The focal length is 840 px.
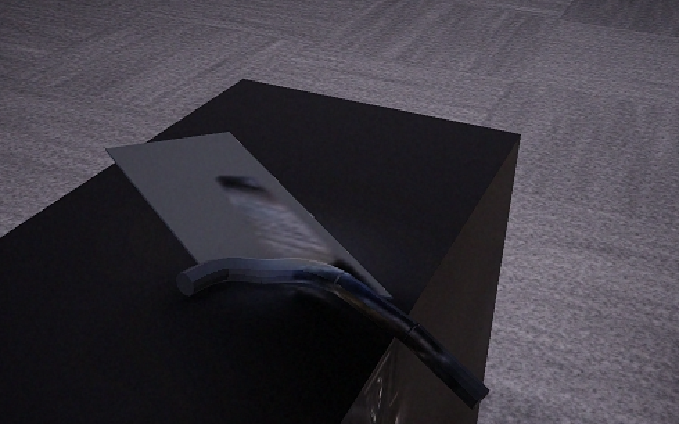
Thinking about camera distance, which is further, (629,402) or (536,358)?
(536,358)

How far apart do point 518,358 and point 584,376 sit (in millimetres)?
97

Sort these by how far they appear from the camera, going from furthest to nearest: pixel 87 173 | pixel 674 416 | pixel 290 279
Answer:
pixel 87 173, pixel 674 416, pixel 290 279

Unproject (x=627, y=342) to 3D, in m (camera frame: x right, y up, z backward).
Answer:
(0.450, -0.205, -1.312)

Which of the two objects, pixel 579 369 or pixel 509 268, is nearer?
pixel 579 369

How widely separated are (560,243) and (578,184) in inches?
9.76

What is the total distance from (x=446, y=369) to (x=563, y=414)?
2.899 feet

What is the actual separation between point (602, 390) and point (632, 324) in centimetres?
18.0

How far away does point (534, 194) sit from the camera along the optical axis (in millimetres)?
1718

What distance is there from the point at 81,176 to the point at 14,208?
0.538 ft

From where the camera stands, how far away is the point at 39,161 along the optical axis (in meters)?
1.784

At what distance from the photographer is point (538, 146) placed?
1917mm

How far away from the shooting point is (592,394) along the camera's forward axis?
120.9 cm

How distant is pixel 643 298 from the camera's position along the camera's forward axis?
4.644 ft

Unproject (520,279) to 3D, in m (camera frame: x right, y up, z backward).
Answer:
(0.314, -0.117, -1.455)

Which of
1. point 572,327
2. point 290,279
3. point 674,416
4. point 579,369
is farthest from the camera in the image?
point 572,327

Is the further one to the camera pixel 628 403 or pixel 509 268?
pixel 509 268

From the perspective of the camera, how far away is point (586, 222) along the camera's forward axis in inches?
64.10

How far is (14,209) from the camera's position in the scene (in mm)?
1608

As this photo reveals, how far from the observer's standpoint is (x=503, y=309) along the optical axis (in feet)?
4.519

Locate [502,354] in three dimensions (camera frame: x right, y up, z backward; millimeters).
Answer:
(249, -217, -1280)

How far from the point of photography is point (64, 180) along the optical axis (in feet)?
5.620

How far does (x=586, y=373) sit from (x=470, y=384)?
96.2cm
